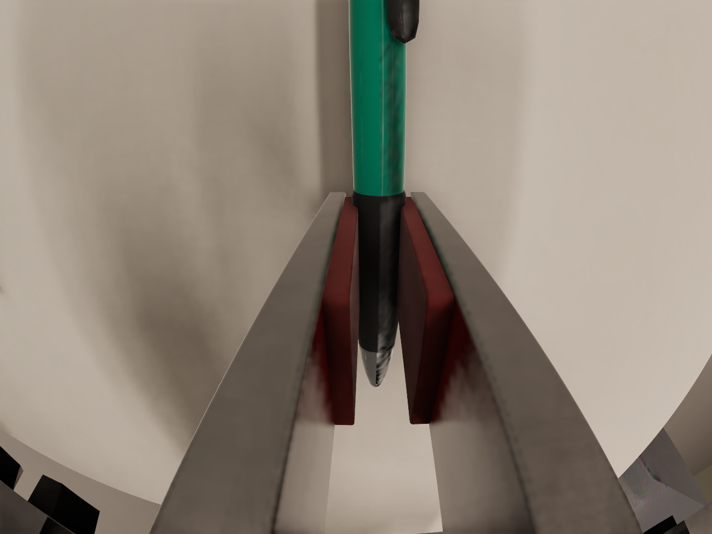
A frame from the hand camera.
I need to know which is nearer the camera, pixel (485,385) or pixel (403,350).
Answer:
Pixel (485,385)
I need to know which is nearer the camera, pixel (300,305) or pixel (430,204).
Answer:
Pixel (300,305)
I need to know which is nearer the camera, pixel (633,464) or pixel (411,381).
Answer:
Pixel (411,381)
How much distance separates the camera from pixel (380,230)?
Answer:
0.064 metres
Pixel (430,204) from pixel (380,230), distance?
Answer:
0.011 metres
